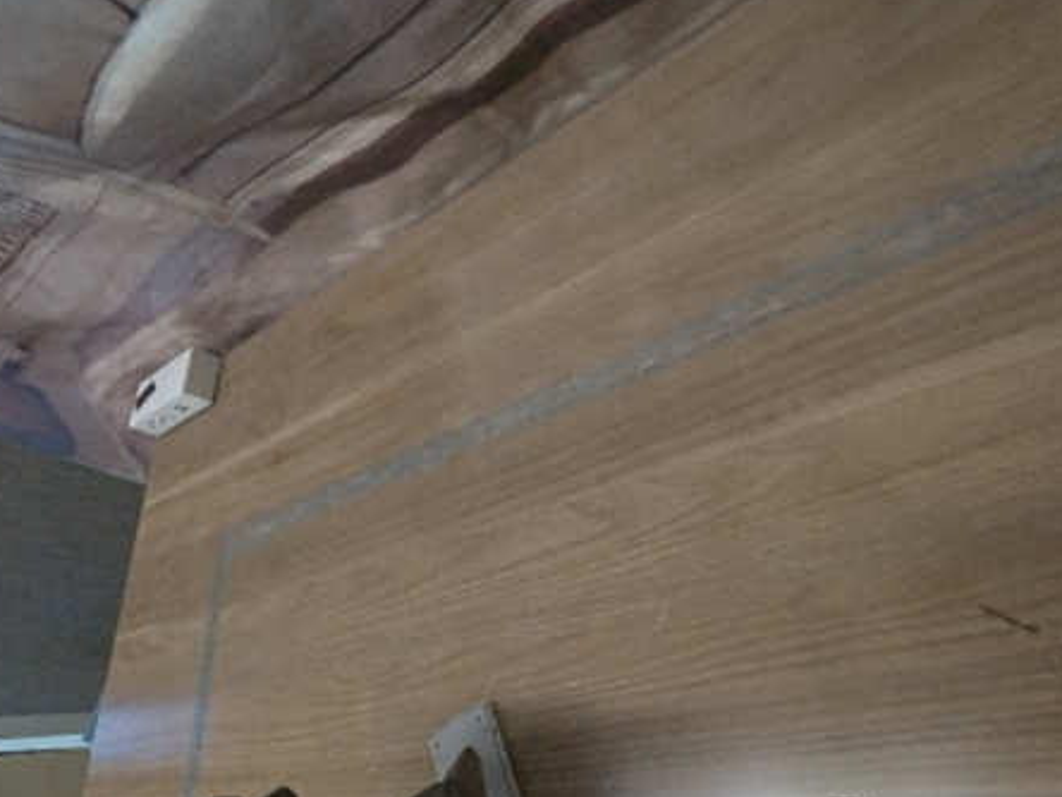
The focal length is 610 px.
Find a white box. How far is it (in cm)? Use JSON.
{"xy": [180, 398], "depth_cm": 79.2}
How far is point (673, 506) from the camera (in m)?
0.381
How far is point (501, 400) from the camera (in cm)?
50.1
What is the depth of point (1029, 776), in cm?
25.0
